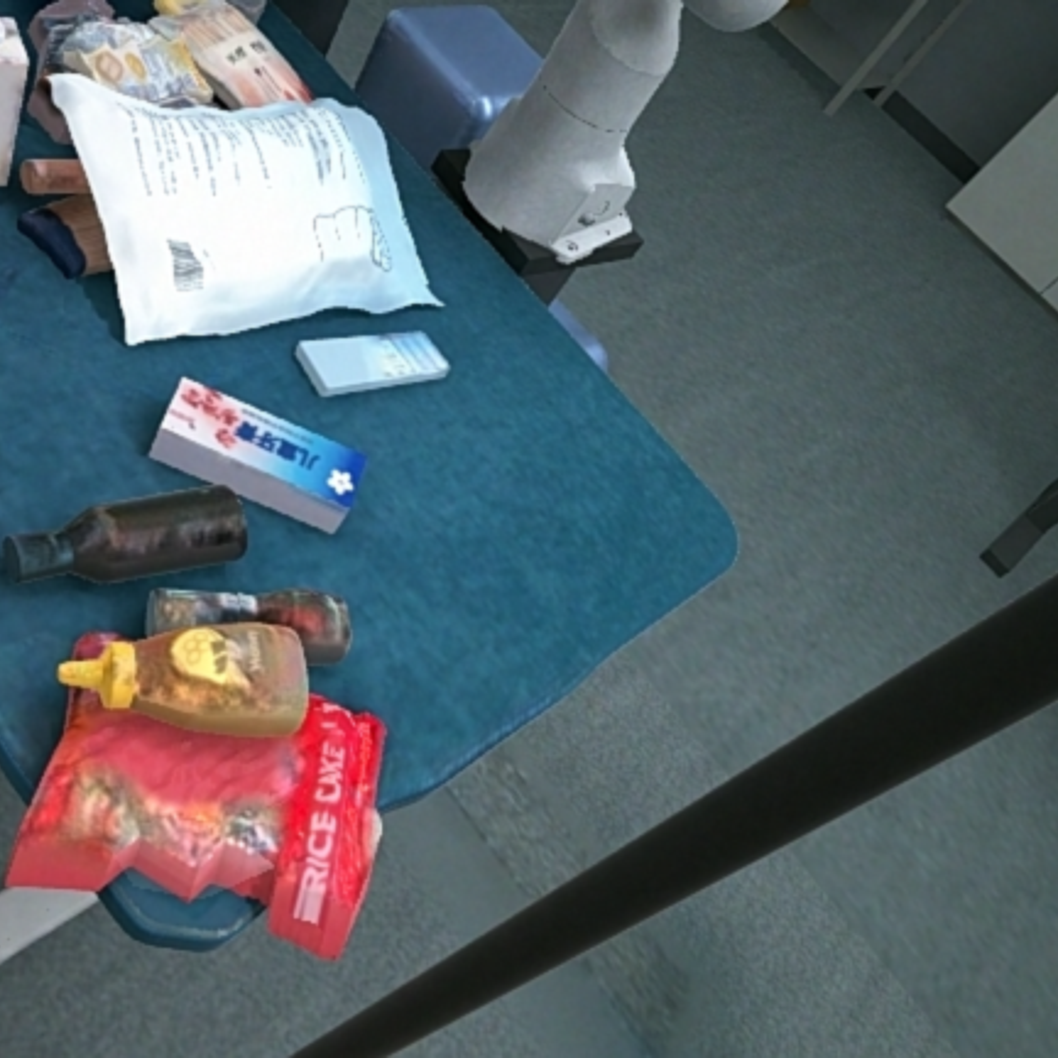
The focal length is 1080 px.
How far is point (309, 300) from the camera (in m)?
0.945
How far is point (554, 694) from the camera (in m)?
0.832
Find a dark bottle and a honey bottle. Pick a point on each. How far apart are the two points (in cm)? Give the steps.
Dark bottle: pixel (172, 535), depth ≈ 71.1 cm
Honey bottle: pixel (182, 672), depth ≈ 63.6 cm
Gap in the image plane ≈ 8.3 cm
Depth gap = 71.1 - 63.6 = 7.5 cm
Straight-line distance = √(gap in the image plane² + depth gap²) = √(8.3² + 7.5²) = 11.2 cm
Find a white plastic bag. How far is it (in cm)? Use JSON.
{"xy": [309, 241], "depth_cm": 93.5}
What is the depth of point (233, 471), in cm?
79.6
